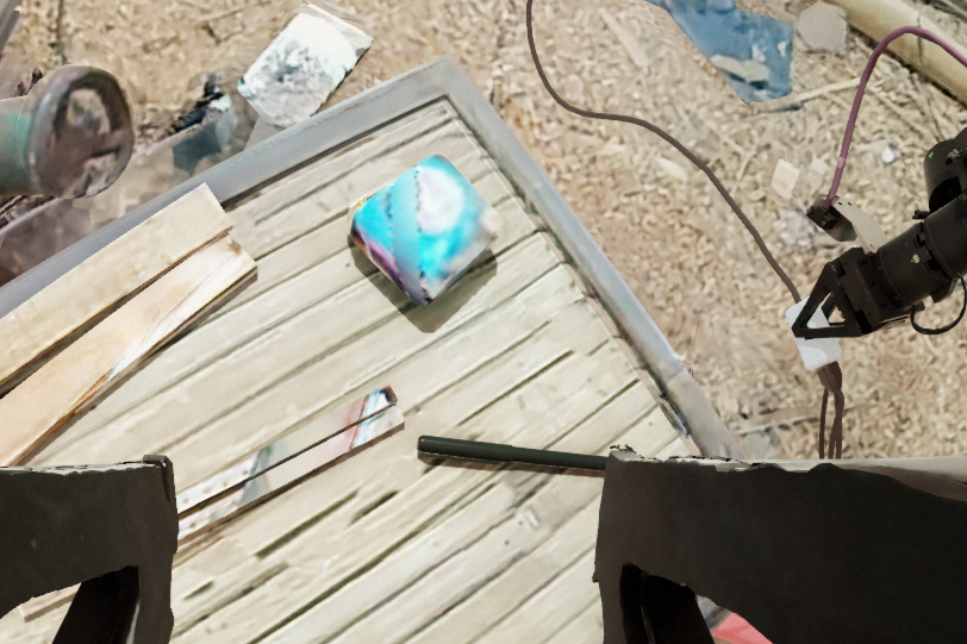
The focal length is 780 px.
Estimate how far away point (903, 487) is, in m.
0.028
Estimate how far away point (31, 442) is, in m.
0.325
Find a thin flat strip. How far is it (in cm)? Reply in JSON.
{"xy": [238, 499], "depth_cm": 33.8}
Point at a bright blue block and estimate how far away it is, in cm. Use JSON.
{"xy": [416, 211], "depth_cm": 37.4}
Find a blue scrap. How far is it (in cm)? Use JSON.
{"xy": [727, 44], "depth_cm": 95.3}
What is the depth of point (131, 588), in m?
0.068
